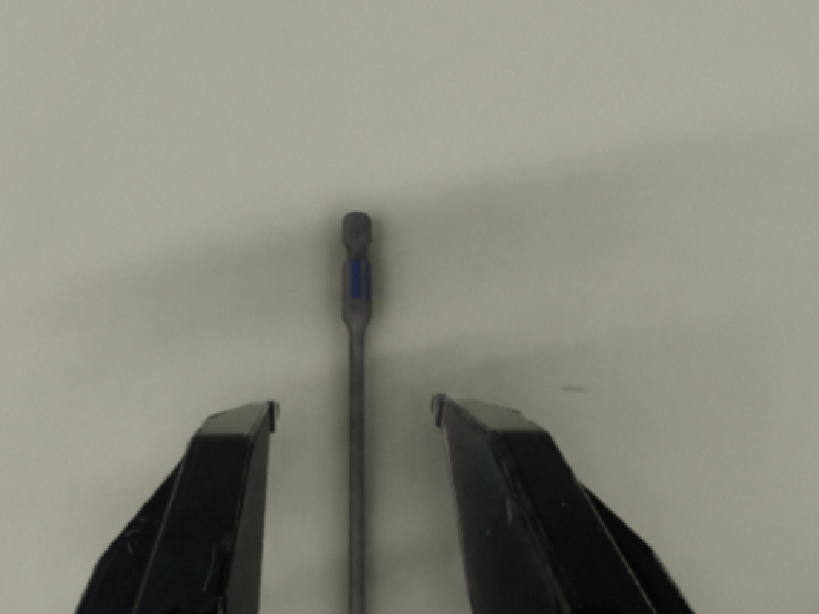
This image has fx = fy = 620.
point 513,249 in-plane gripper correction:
4.2 cm to the right / 1.1 cm up.
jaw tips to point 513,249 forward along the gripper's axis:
5.3 cm.
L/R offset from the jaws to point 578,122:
6.3 cm to the right.
